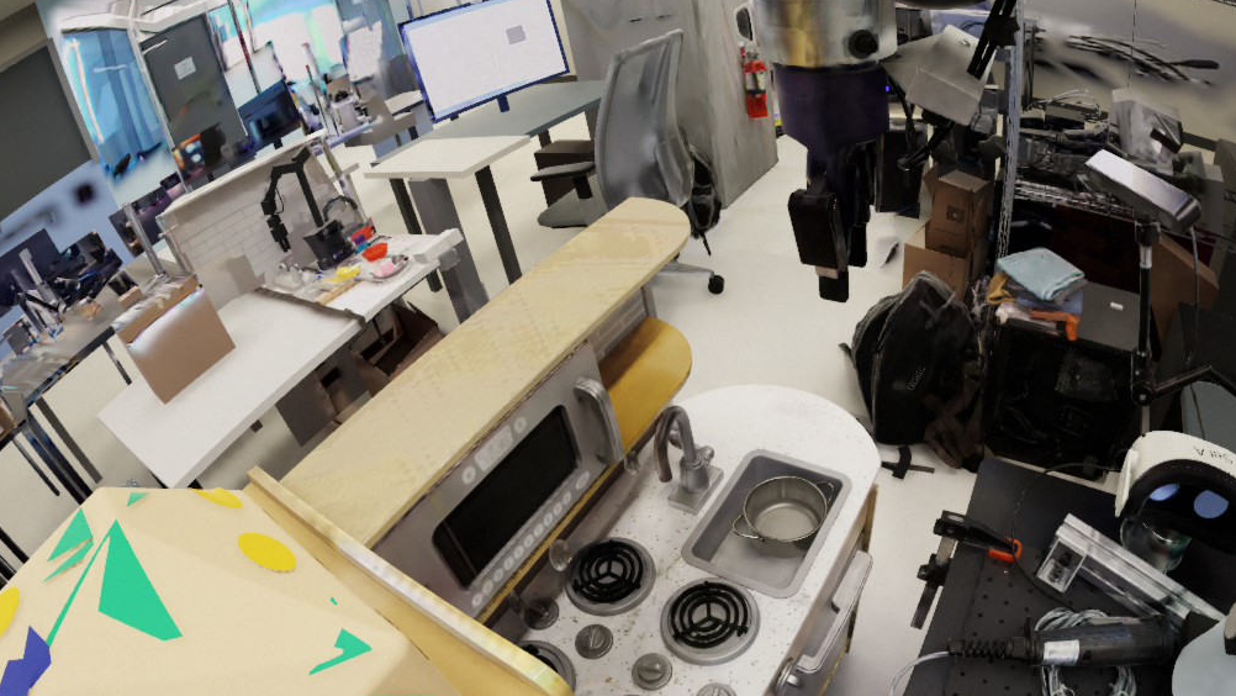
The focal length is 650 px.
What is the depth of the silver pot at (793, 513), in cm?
104.0
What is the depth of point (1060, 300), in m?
1.29
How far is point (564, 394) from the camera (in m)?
0.64
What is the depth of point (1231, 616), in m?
0.38
